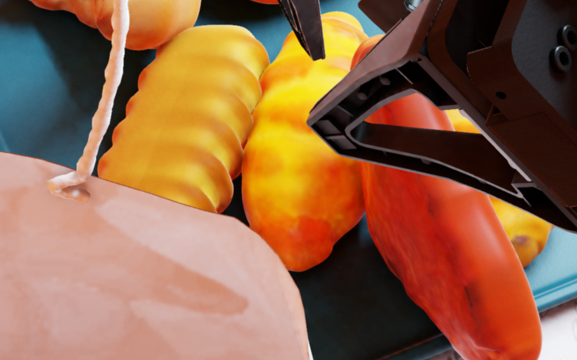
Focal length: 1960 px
- Any idea how far the reddish pastry at (459, 246) is from the spot at (458, 225) (centimeters)? Answer in JSON.
- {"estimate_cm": 0.8}
- What's the camera's distance to the reddish pastry at (459, 246) (centimeters)? Answer in JSON.
- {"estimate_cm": 75.1}
- Please identify which of the spot at (65, 220) and the spot at (576, 295) is nearest the camera. Answer in JSON.
- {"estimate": "spot at (65, 220)"}
- Distance of the spot at (298, 121) from the lens (centimeters)? Answer in JSON.
- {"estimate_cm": 83.3}
- Estimate the distance from the camera to the spot at (349, 85). (in centimeters) Answer in JSON.
- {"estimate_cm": 48.1}
- Given the spot at (536, 108) and the spot at (458, 225), return the one farther from the camera. Answer in JSON.
- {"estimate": "spot at (458, 225)"}
